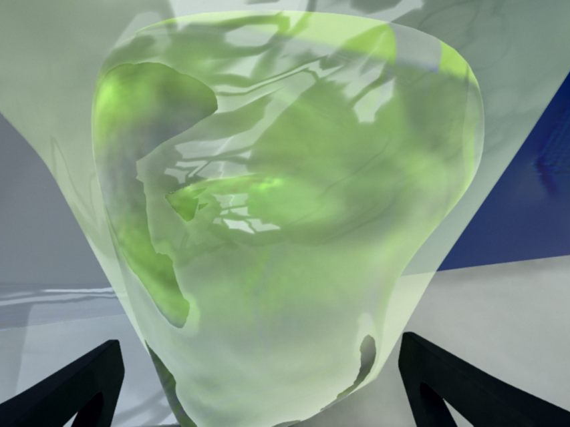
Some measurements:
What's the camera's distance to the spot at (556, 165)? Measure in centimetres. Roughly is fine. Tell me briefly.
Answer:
Around 15 cm.
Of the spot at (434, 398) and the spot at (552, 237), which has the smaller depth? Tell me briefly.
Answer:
The spot at (434, 398) is nearer.
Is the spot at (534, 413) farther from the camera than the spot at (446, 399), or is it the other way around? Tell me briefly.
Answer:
It's the spot at (446, 399).
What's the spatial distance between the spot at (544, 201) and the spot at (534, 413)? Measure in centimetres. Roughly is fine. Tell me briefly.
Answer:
About 13 cm.
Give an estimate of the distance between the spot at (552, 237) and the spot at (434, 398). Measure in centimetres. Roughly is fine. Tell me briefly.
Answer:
~14 cm
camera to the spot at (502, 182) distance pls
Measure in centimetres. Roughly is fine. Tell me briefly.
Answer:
Around 15 cm.
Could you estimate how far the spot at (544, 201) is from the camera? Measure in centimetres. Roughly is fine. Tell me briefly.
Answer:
17 cm, roughly.
